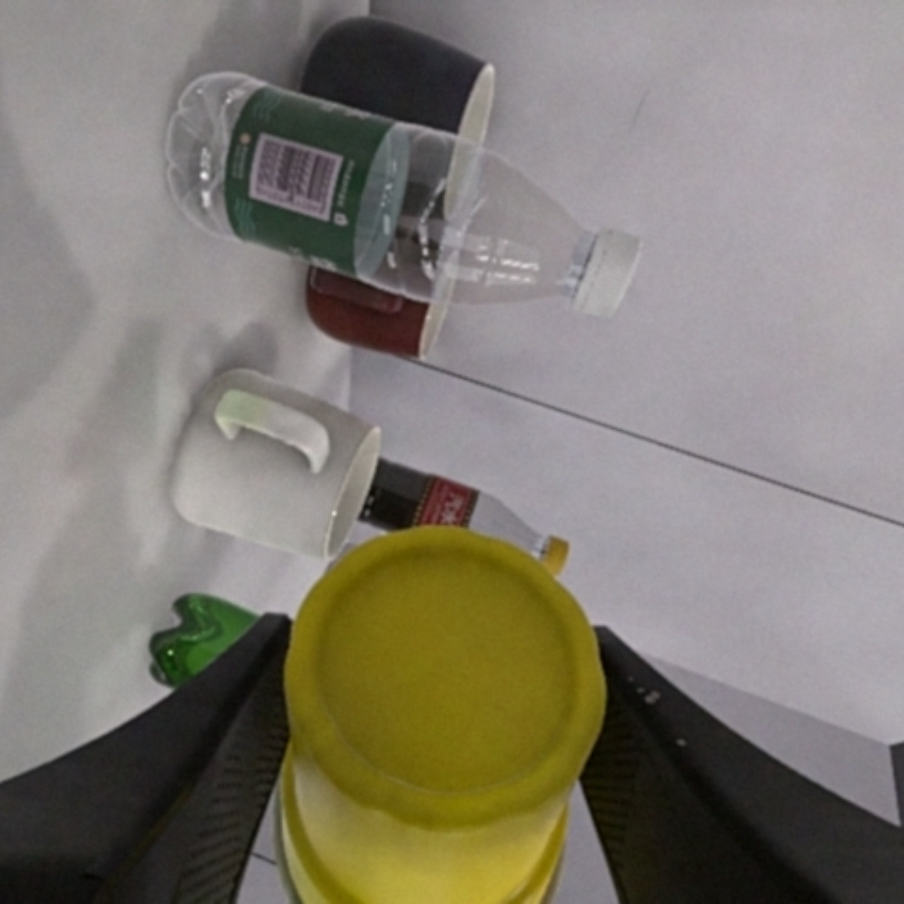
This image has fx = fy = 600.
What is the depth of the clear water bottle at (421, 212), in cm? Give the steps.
Actual size ≈ 15.9 cm
Edges: (168, 132), (587, 265)
Size in the image = √((587 − 168)² + (265 − 132)²) = 440 px
Distance from the camera = focal length × actual size ÷ size in the image = 600 × 15.9 ÷ 440 = 21.7 cm
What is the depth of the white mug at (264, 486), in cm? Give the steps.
Actual size ≈ 8.5 cm
Edges: (245, 538), (300, 392)
Size in the image = √((300 − 245)² + (538 − 392)²) = 156 px
Distance from the camera = focal length × actual size ÷ size in the image = 600 × 8.5 ÷ 156 = 32.7 cm
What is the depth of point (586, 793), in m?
0.102
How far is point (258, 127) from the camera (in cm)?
21.4
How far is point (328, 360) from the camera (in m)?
0.525
